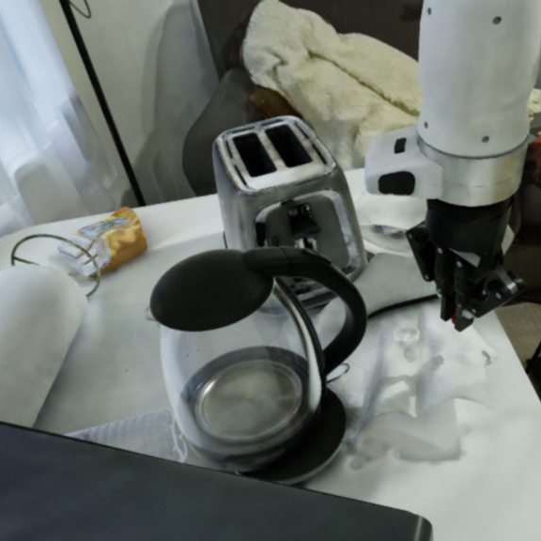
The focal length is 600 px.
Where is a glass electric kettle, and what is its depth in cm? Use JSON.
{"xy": [270, 366], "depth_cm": 53.7}
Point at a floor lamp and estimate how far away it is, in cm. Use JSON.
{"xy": [66, 5], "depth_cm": 131.7}
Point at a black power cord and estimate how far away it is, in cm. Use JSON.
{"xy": [532, 301], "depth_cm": 79.4}
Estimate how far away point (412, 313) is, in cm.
76.8
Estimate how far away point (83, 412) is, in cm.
71.8
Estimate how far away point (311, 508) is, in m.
0.354
